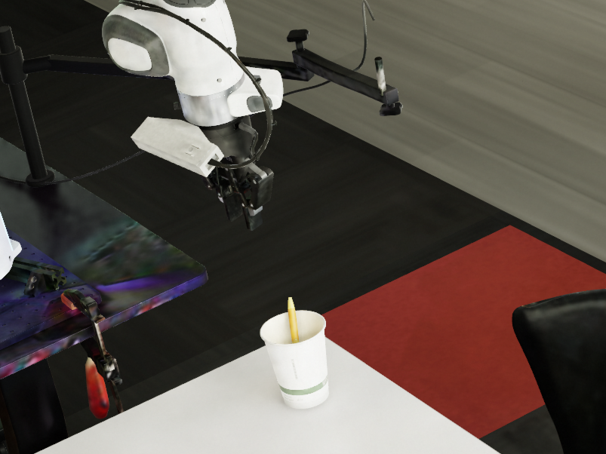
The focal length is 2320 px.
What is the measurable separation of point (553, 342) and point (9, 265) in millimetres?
776

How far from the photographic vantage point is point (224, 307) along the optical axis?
192.01 inches

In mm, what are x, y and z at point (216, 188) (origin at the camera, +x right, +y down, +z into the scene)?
(-113, -51, 3026)

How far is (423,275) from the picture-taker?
4850 millimetres

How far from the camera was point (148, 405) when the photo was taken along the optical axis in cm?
317.1

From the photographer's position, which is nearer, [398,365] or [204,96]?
[204,96]

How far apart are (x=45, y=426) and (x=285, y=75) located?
60.9cm

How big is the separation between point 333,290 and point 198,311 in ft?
0.940

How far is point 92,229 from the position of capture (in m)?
3.473

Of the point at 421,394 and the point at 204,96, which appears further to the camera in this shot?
the point at 421,394

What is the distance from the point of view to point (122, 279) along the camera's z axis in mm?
3319

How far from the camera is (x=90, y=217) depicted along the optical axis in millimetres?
3508

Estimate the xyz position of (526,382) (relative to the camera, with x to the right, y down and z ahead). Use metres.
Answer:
(0.425, 0.296, 4.417)

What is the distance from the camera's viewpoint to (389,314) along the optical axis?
4731 mm

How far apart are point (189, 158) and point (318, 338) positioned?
1.115 ft

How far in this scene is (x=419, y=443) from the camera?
9.763ft

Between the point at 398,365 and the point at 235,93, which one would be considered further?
the point at 398,365

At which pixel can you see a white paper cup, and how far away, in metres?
(295, 363), 3.051 metres
